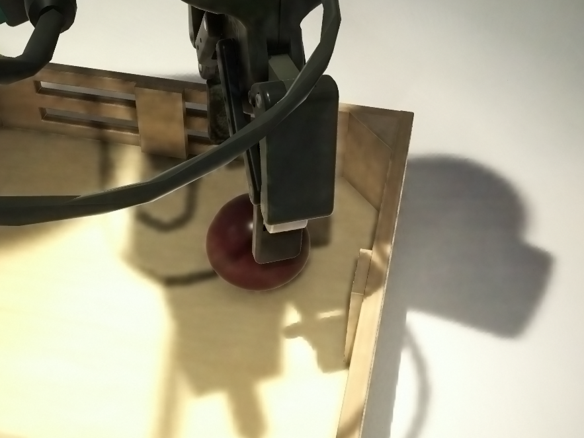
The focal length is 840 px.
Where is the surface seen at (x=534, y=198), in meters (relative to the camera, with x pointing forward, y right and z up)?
(0.519, 0.150, 0.013)

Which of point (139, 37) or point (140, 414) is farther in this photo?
point (139, 37)

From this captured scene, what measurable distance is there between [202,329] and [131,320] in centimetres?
3.7

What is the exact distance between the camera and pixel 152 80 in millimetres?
507

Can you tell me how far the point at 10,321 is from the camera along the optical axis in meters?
0.424

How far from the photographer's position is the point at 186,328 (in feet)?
1.392

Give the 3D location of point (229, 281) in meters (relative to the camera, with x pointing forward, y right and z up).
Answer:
(0.430, -0.032, -0.032)

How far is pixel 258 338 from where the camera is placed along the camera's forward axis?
42.1cm

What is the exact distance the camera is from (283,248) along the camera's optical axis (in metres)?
0.373

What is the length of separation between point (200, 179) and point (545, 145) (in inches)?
9.15

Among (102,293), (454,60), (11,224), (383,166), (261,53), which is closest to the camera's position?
(11,224)

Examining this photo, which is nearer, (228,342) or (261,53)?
(261,53)

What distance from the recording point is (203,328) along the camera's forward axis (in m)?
0.425

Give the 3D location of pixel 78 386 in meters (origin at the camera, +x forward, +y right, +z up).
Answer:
(0.395, -0.101, -0.079)

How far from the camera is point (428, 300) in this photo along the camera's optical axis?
45.2 centimetres

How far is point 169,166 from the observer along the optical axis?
523 millimetres

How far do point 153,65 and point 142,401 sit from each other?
0.308 meters

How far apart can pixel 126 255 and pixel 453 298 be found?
18.0cm

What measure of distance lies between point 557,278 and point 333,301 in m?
0.129

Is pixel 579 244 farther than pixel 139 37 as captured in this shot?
No

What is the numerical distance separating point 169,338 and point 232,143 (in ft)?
0.745

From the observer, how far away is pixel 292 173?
313mm

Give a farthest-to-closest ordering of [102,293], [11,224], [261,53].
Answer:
[102,293] → [261,53] → [11,224]
